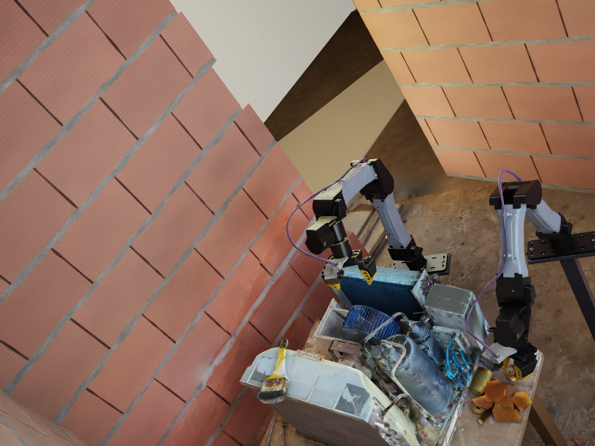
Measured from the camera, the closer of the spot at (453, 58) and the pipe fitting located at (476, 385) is the pipe fitting located at (476, 385).
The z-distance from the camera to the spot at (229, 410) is 8.4 ft.
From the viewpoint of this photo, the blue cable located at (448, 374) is 5.6 ft away.
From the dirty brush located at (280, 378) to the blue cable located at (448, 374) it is 1.5 ft.
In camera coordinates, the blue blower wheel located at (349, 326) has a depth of 6.0 ft.
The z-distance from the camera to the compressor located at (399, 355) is 5.4 ft.
